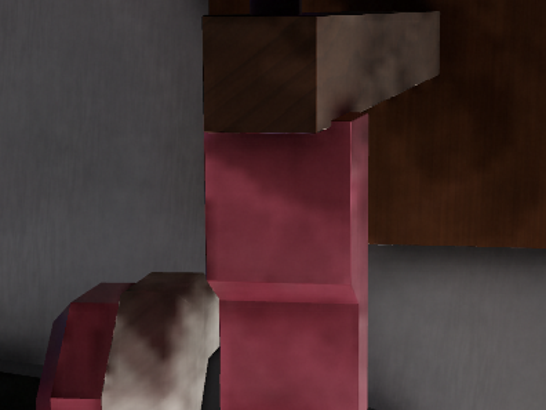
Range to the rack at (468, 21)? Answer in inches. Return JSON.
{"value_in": 15.1}

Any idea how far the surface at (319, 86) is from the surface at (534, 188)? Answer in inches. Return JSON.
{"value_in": 7.4}

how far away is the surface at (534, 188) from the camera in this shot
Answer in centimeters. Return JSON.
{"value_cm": 38.6}

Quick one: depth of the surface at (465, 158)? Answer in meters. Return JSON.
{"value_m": 0.389}

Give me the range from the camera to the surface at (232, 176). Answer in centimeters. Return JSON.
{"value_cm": 22.4}

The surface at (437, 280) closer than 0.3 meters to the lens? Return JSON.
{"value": false}

